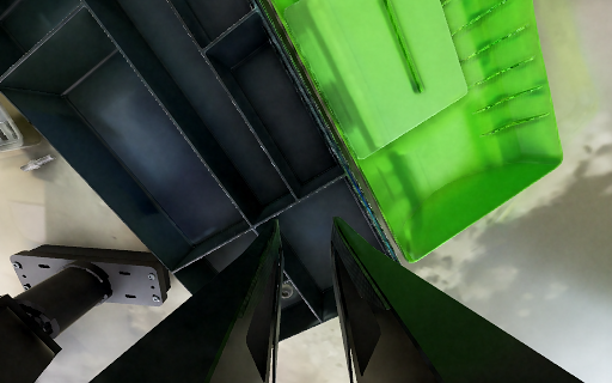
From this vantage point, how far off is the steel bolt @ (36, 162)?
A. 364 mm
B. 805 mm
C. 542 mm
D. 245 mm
D
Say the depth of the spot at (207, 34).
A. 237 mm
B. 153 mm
B
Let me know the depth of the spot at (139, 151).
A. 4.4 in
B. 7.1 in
B
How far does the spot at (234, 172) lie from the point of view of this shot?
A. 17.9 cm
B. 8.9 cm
A
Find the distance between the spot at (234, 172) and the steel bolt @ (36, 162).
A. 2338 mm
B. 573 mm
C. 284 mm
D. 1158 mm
C
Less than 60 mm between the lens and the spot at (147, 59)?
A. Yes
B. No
B
